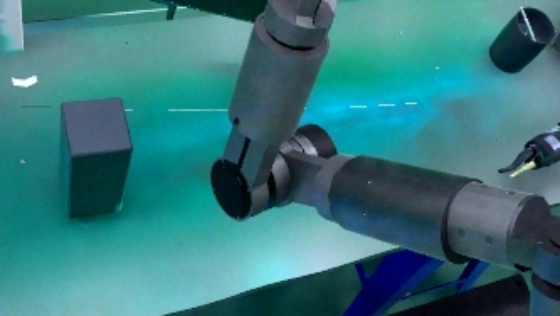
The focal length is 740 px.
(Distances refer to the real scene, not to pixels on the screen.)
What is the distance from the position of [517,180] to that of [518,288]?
18.88 inches

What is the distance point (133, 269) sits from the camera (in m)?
0.892

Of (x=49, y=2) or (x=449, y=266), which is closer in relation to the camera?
(x=49, y=2)

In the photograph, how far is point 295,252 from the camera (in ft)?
3.131

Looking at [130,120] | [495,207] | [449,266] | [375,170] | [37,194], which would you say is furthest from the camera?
[449,266]

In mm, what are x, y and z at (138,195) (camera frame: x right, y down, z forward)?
(-174, 47, 935)

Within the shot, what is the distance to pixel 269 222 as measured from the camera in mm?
964

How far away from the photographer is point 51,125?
3.109 ft

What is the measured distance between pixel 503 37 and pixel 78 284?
732 mm

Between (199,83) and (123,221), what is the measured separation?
227 millimetres

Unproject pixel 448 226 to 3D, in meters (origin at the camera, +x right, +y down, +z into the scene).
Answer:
(0.121, 0.049, 0.527)

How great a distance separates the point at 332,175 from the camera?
0.616 metres

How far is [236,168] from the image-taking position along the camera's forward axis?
2.168ft

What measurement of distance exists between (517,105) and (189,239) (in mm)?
580

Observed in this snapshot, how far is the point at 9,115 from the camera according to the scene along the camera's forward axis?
94.0 cm

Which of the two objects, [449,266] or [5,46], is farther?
[449,266]

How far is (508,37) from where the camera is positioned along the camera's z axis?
3.746ft
